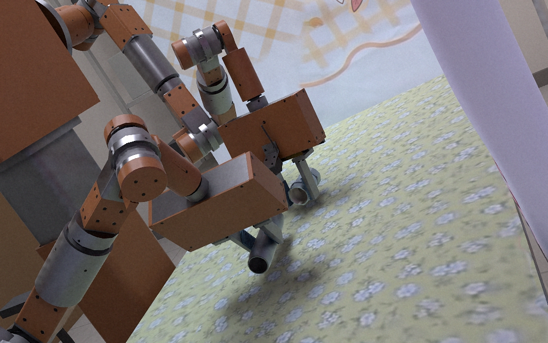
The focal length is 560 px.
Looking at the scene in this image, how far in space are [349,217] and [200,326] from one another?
267mm

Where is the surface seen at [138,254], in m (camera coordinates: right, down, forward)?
(-0.247, 0.152, 1.024)

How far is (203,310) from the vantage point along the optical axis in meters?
0.82

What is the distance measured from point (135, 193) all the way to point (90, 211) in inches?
2.84

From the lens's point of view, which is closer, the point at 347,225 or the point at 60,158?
the point at 347,225

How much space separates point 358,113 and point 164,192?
0.69 m

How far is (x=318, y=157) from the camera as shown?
3.854 ft

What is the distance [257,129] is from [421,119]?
0.33 m

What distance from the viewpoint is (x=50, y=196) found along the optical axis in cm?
94.2

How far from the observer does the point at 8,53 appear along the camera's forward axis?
0.92 meters

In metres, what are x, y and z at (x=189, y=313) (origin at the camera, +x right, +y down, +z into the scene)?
(-0.127, 0.212, 0.840)

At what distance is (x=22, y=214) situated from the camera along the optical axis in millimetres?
979

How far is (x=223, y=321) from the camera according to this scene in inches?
29.96

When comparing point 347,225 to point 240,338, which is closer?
point 240,338

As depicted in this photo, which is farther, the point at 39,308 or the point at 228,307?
the point at 228,307

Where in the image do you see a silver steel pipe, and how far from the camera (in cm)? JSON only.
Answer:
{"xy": [263, 249], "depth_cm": 77.2}

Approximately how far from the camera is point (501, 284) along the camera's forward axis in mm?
534

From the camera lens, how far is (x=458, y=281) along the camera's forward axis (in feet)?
1.88
